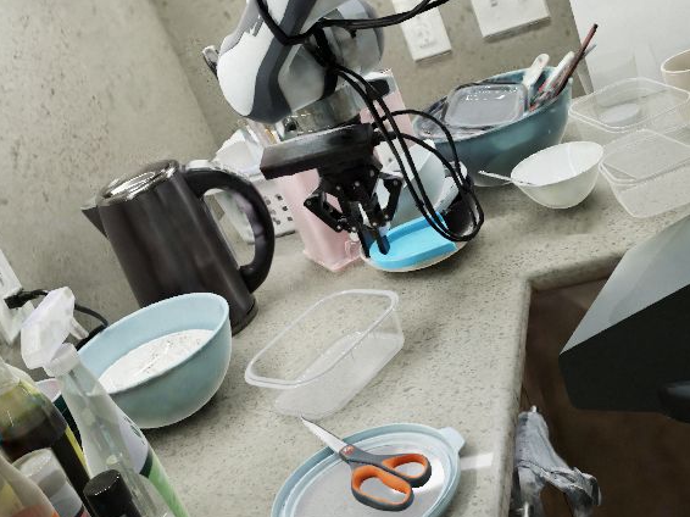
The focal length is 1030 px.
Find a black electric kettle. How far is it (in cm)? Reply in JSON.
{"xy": [160, 212], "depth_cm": 134.0}
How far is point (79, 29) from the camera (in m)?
1.597
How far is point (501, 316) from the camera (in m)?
1.203
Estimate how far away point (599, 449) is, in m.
1.402
